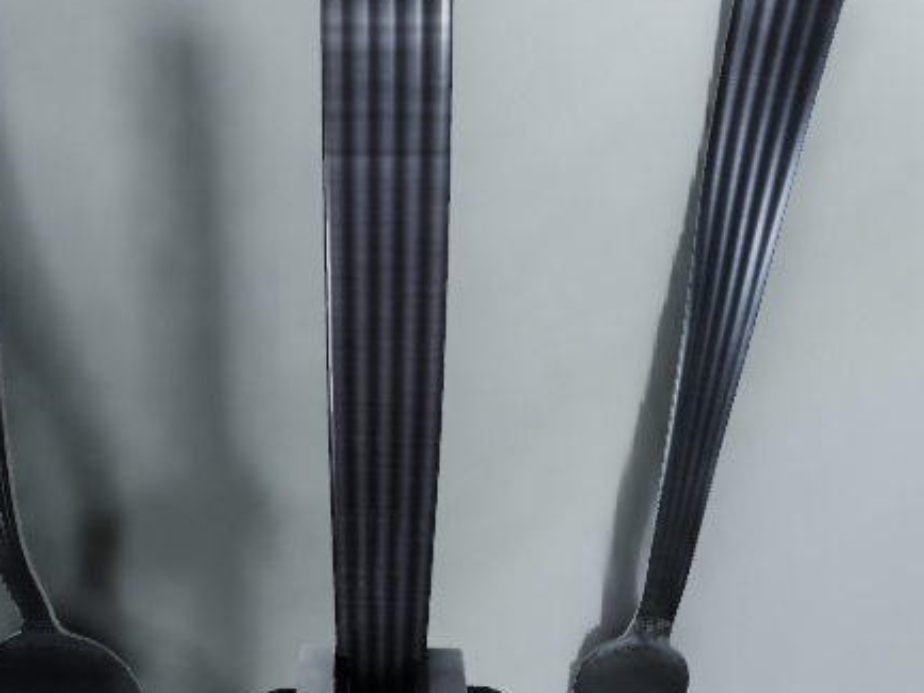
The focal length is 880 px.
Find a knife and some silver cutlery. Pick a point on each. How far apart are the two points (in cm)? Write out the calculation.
Knife: pixel (363, 303), depth ≈ 9.1 cm
Silver cutlery: pixel (771, 109), depth ≈ 13.7 cm
Offset across the image ≈ 7.1 cm
Depth offset = 13.7 − 9.1 = 4.6 cm
Straight-line distance = √(offset across the image² + depth offset²) = √(7.1² + 4.6²) = 8.5 cm
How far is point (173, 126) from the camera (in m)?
0.142
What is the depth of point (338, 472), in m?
0.100
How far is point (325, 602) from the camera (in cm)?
19.0
